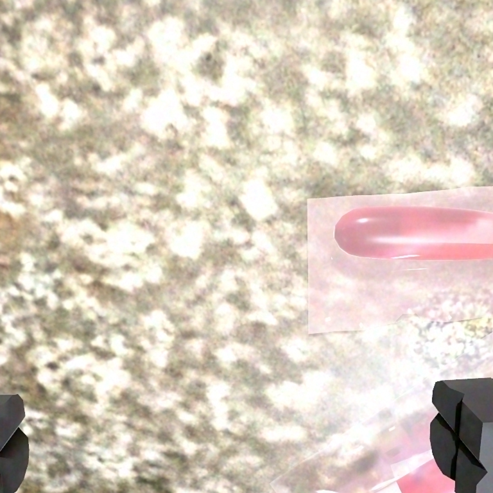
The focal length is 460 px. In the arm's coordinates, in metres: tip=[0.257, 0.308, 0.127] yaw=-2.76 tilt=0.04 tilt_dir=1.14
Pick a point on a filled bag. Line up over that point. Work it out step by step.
Filled bag: at (406, 272)
Going straight down, the gripper lands at: (236, 281)
Offset right in the image: about 0.057 m
Offset up in the image: about 0.008 m
Image right, in the arm's axes = (cos(yaw), sin(yaw)) = (cos(-2.76), sin(-2.76)) = (-0.928, -0.372)
Image up, in the arm's axes = (-sin(yaw), cos(yaw)) = (0.372, -0.928)
Move = offset right * image right + offset up * image up = 0.057 * (-0.928, -0.372) + 0.008 * (0.372, -0.928) = (-0.050, -0.029) m
New position = tip + move = (0.257, 0.308) + (-0.050, -0.029) = (0.207, 0.279) m
Distance to move = sqrt((-0.050)^2 + (-0.029)^2) = 0.058 m
Already lined up (within 0.02 m)? 0.058 >= 0.02, so no
